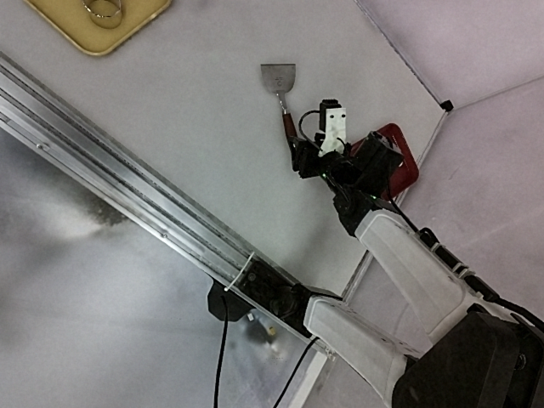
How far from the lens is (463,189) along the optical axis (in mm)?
624

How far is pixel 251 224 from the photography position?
586 mm

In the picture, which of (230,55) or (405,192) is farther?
(405,192)

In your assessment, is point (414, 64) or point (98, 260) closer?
point (98, 260)

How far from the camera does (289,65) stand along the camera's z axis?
62.1 centimetres

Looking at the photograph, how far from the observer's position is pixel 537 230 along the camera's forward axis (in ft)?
1.48

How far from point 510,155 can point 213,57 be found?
2.239ft

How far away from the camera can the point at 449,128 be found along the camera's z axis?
0.81 meters

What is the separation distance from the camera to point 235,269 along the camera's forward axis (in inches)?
21.86

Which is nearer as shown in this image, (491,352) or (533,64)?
(491,352)

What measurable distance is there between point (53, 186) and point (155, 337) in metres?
0.32

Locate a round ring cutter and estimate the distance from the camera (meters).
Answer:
[106,24], 0.492 meters

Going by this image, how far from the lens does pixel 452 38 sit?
28.23 inches

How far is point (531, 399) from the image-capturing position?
20.6cm

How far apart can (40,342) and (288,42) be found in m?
0.78

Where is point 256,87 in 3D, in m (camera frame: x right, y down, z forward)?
(-0.036, -0.266, 0.612)

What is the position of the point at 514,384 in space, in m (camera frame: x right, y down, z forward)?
(0.208, 0.155, 0.229)

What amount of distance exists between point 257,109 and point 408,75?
505mm

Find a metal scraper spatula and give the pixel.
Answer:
(280, 74)
